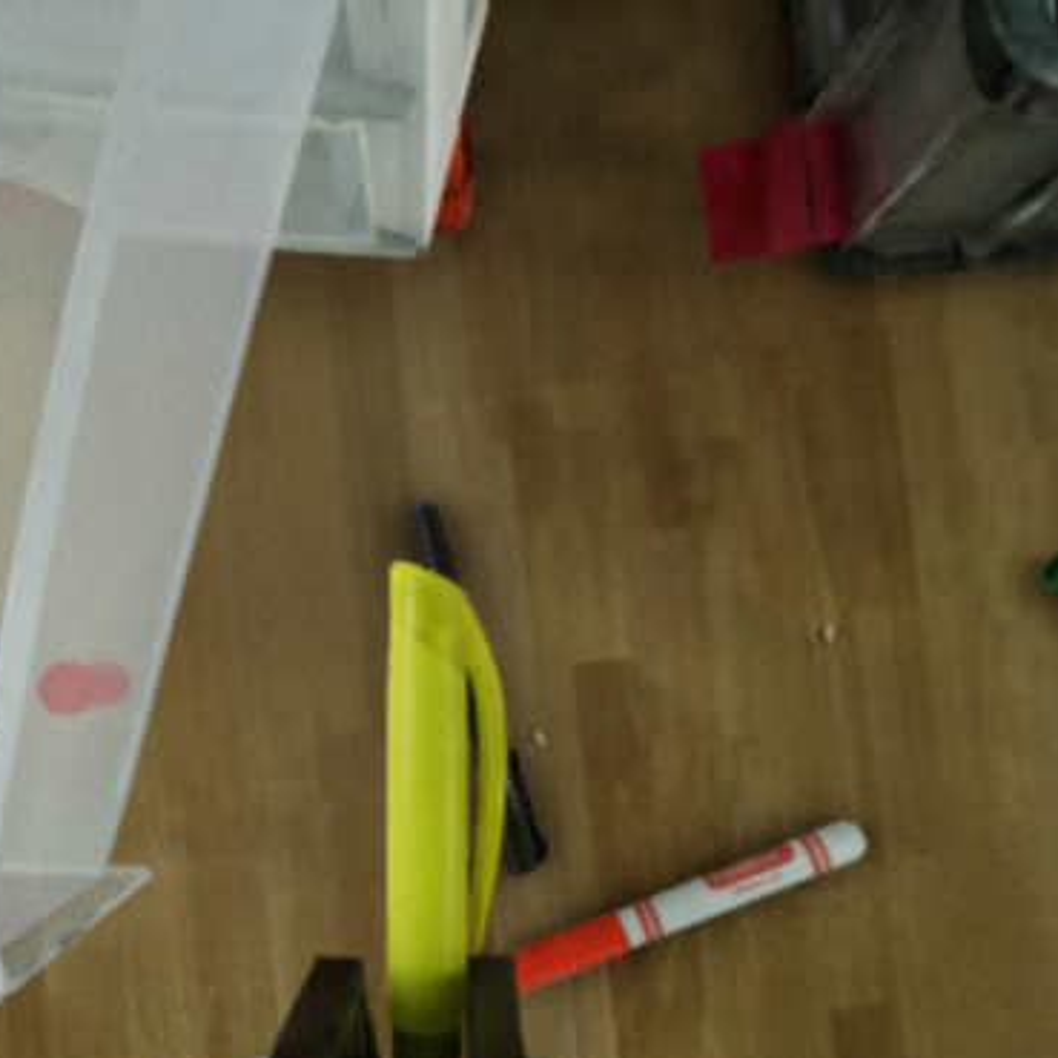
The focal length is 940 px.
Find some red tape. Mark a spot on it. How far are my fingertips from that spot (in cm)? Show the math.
Where the fingertips would meet: at (425, 1035), depth ~ 13.4 cm
Red tape: at (732, 173), depth ~ 35.4 cm
Ahead = object depth - fingertip depth = 35.4 - 13.4 = 22.0 cm
Right of the fingertips ~ 10.7 cm
Down from the fingertips ~ -22.7 cm
Distance = sqrt(ahead**2 + right**2 + down**2) = sqrt(22.0**2 + 10.7**2 + (-22.7)**2) = 33.4 cm
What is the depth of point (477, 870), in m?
0.131
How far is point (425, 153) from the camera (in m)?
0.241
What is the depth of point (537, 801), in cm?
34.6
